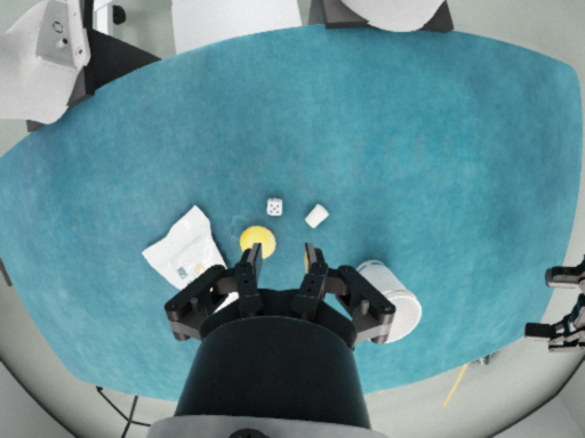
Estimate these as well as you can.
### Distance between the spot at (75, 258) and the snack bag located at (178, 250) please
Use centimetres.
roughly 24.7 centimetres

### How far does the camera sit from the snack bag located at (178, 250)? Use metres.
Maybe 0.332 metres.

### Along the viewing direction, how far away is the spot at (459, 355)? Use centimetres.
That's 43.9 centimetres.

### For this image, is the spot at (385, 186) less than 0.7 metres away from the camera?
yes

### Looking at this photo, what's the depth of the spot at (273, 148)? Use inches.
Approximately 11.7 inches.

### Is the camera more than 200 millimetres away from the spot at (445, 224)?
yes

